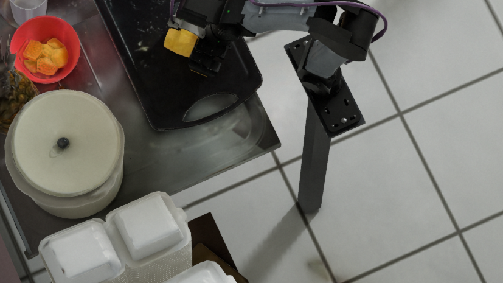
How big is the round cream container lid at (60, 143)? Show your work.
Actual size: about 20.2 cm
Opposite edges: (11, 143), (120, 143)
Size in pixels = 120 - 11 = 109 px
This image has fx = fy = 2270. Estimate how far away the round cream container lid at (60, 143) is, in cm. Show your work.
Distance = focal length * actual size / size in pixels = 2270 * 20.2 / 109 = 420.7 cm
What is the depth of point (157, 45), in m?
4.500
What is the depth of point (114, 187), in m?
4.340
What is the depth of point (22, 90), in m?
4.308
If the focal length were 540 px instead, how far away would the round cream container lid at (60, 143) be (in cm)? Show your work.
Distance = focal length * actual size / size in pixels = 540 * 20.2 / 109 = 100.1 cm
